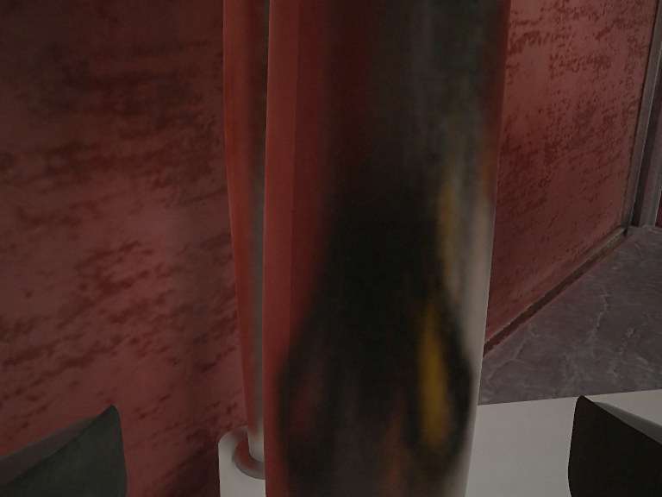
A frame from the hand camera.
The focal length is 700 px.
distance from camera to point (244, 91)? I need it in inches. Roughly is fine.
9in
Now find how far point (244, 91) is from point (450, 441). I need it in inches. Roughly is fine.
6in
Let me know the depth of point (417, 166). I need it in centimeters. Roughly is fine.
6cm
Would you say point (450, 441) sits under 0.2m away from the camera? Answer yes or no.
Yes
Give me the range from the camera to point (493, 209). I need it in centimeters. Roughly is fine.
7cm
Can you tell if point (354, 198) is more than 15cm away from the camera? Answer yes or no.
No
